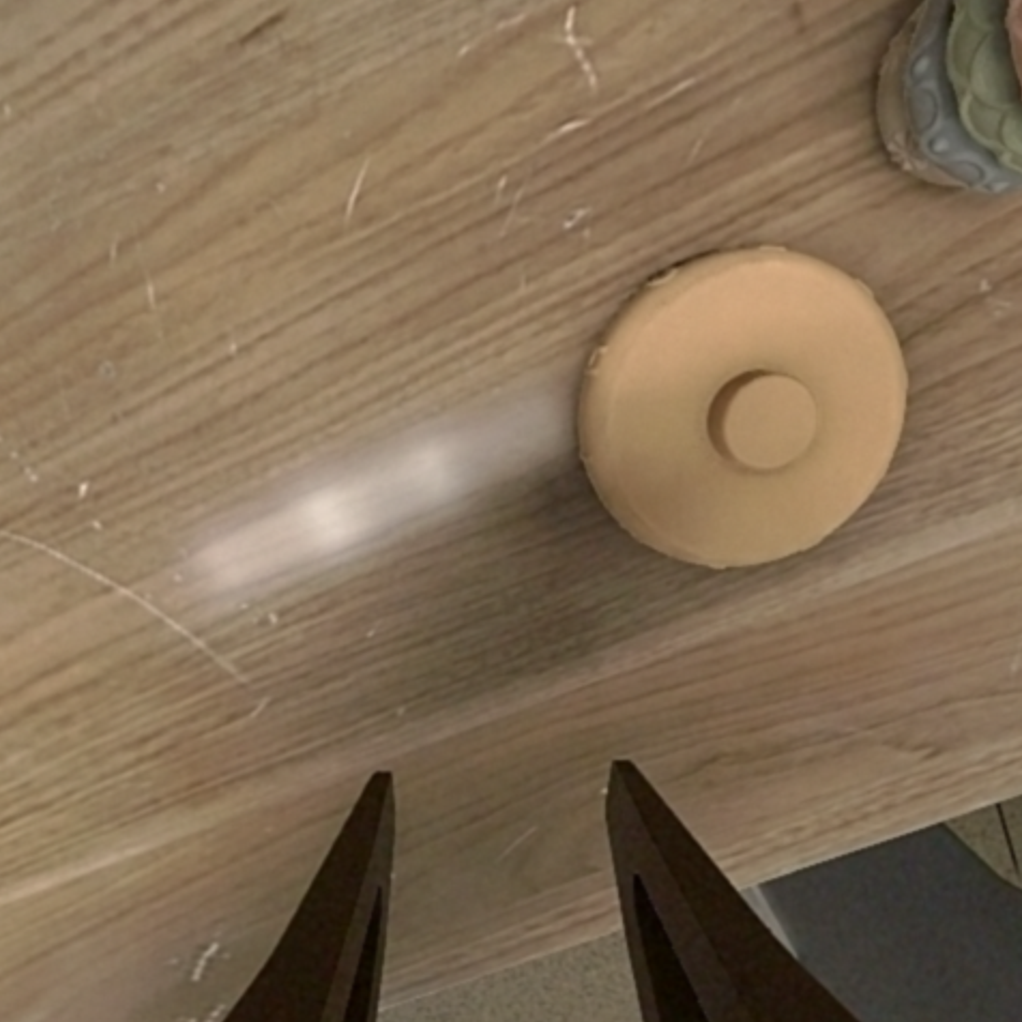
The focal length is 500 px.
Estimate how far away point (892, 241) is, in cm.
15.0
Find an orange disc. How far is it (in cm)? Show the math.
Location: (720, 473)
Endpoints: (584, 464), (899, 350)
Size in the image = √((899 - 584)² + (464 - 350)²) = 335 px
Actual size ≈ 9.1 cm
Depth = focal length × actual size / size in the image = 500 × 9.1 / 335 = 13.6 cm
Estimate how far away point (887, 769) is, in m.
0.186
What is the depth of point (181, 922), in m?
0.198
